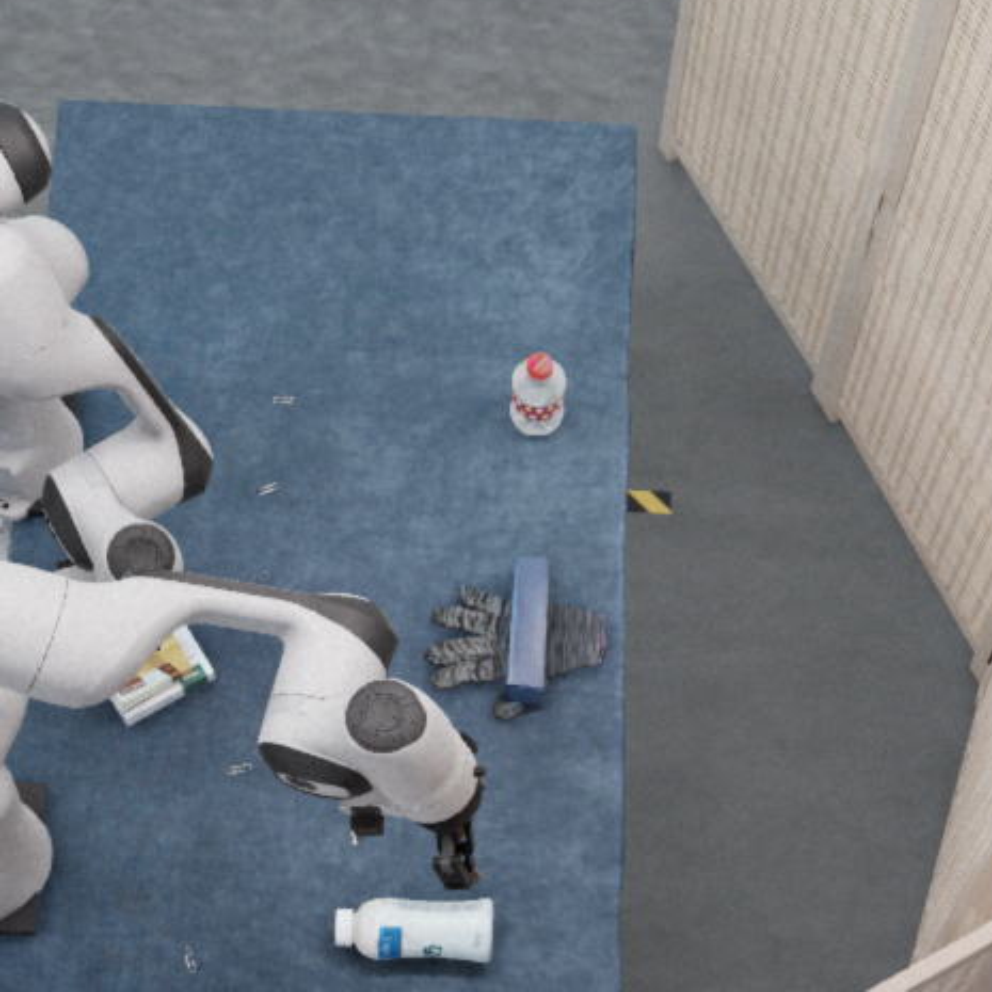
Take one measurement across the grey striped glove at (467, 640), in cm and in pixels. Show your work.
Actual span ~ 11.9 cm
Edge pixels: (464, 684), (471, 587)
Span in the image = sqrt((471 - 464)**2 + (684 - 587)**2) = 97 px
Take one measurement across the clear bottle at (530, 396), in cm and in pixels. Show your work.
Actual span ~ 6.0 cm
Edge pixels: (512, 395), (563, 399)
Span in the image = sqrt((563 - 512)**2 + (399 - 395)**2) = 51 px
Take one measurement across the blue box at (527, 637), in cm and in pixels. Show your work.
Actual span ~ 17.1 cm
Edge pixels: (523, 703), (533, 557)
Span in the image = sqrt((533 - 523)**2 + (703 - 557)**2) = 146 px
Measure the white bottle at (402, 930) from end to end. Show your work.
Actual span ~ 15.3 cm
Edge pixels: (352, 930), (492, 930)
Span in the image = 492 - 352 = 140 px
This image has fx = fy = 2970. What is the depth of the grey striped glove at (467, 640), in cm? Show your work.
Depth = focal length * actual span / span in the image = 2970 * 11.9 / 97 = 364.4 cm
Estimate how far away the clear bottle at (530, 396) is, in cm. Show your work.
Depth = focal length * actual span / span in the image = 2970 * 6.0 / 51 = 349.4 cm
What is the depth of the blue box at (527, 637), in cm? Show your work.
Depth = focal length * actual span / span in the image = 2970 * 17.1 / 146 = 347.9 cm
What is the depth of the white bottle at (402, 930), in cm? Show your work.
Depth = focal length * actual span / span in the image = 2970 * 15.3 / 140 = 324.6 cm
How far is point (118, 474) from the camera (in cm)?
305.5
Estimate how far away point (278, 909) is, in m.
3.282
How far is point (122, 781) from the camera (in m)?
3.328
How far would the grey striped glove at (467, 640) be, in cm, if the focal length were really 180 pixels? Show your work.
Depth = focal length * actual span / span in the image = 180 * 11.9 / 97 = 22.1 cm
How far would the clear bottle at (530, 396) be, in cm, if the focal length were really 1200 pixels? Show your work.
Depth = focal length * actual span / span in the image = 1200 * 6.0 / 51 = 141.2 cm
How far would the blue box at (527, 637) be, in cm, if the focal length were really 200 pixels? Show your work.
Depth = focal length * actual span / span in the image = 200 * 17.1 / 146 = 23.4 cm
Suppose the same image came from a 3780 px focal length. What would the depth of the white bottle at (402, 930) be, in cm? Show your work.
Depth = focal length * actual span / span in the image = 3780 * 15.3 / 140 = 413.1 cm
